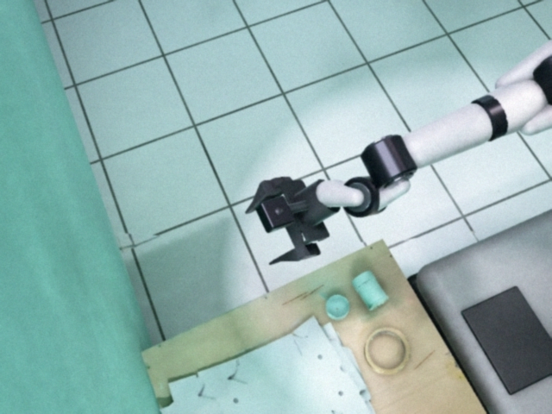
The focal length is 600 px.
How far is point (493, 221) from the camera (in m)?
1.666
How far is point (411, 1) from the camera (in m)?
2.020
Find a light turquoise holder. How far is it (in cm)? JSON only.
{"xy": [371, 289], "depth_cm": 123.8}
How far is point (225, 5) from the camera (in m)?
2.019
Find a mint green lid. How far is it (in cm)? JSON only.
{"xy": [333, 304], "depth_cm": 126.9}
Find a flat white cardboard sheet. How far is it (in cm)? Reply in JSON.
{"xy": [337, 348], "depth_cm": 121.7}
